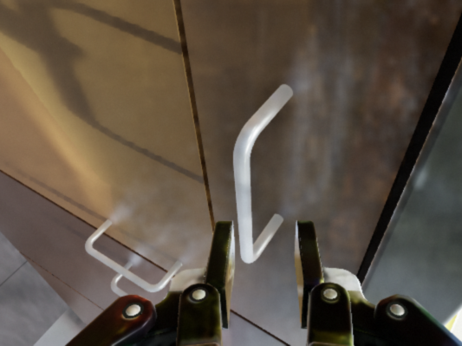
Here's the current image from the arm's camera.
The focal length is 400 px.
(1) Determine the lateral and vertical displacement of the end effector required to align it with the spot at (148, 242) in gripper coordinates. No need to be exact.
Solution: Left 12 centimeters, then down 15 centimeters
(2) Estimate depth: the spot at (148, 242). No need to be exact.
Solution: ~41 centimeters
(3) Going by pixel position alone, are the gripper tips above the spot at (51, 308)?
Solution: Yes
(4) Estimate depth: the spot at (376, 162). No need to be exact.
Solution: ~17 centimeters
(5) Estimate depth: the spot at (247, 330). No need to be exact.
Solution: ~43 centimeters
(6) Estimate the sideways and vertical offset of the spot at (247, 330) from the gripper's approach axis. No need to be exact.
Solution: Left 2 centimeters, then down 25 centimeters
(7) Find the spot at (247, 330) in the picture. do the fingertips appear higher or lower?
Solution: Higher
